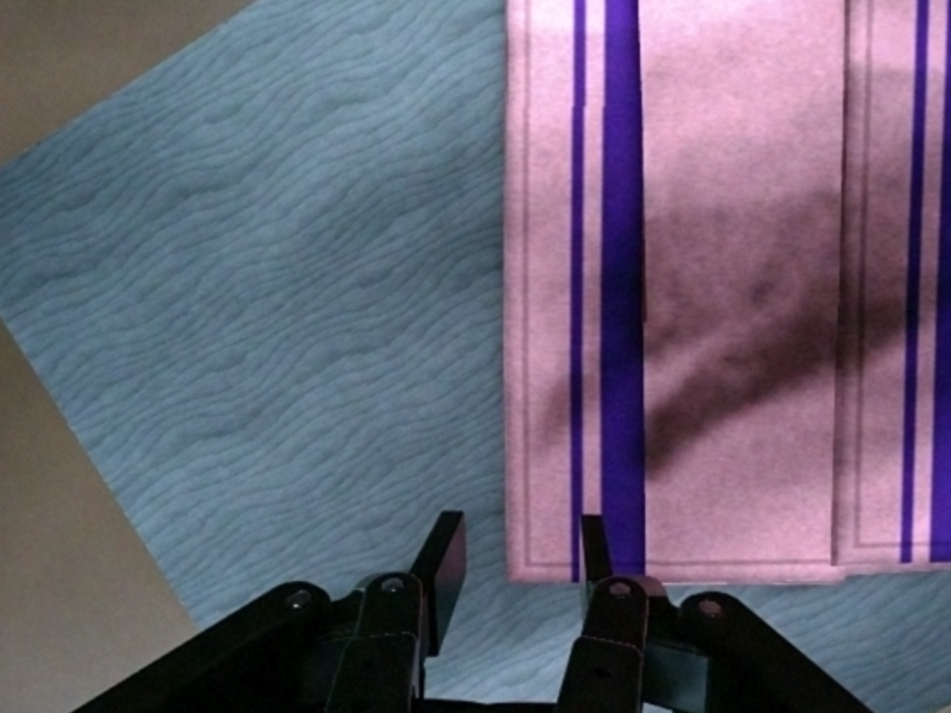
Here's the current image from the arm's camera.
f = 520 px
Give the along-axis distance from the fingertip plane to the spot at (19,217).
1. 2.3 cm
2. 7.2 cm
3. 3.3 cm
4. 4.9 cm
4
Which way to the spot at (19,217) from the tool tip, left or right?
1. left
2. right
1
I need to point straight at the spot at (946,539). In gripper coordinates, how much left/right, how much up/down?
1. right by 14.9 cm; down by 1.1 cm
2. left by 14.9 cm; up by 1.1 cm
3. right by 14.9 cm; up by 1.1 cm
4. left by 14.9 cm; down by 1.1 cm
1
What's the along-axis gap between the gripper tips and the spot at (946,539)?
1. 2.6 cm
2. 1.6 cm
1
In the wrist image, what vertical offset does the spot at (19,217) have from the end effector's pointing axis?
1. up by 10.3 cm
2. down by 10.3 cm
1
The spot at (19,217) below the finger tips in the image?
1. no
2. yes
1
